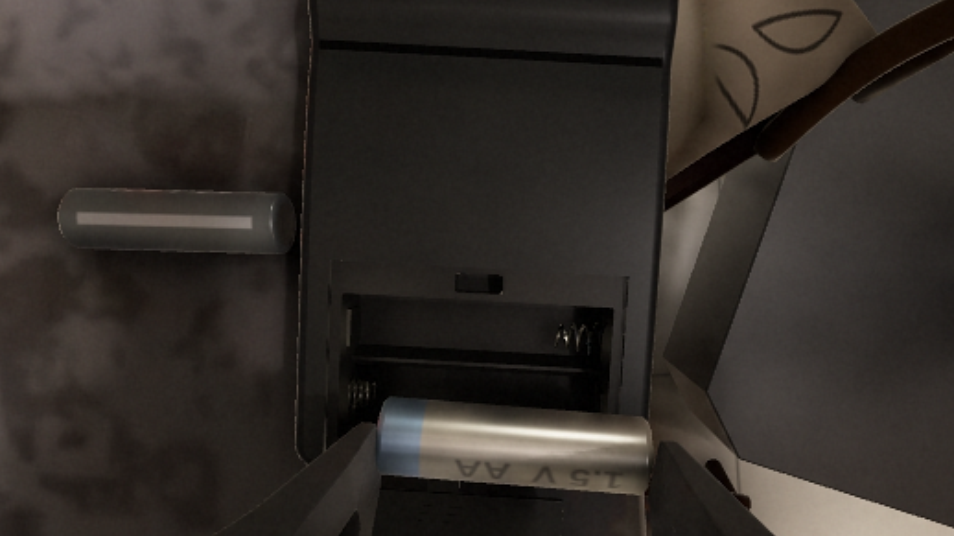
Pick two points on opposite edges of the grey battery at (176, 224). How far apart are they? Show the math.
True size ~ 1.4 cm
Opposite edges: (176, 250), (177, 190)
Size in pixels = sqrt((177 - 176)**2 + (250 - 190)**2) = 60 px
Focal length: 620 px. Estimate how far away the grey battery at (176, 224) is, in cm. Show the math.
Depth = focal length * true size / size in pixels = 620 * 1.4 / 60 = 14.5 cm
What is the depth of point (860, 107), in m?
0.65
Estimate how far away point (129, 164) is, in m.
0.15
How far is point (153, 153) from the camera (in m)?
0.15
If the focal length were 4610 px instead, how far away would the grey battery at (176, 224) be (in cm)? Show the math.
Depth = focal length * true size / size in pixels = 4610 * 1.4 / 60 = 107.6 cm
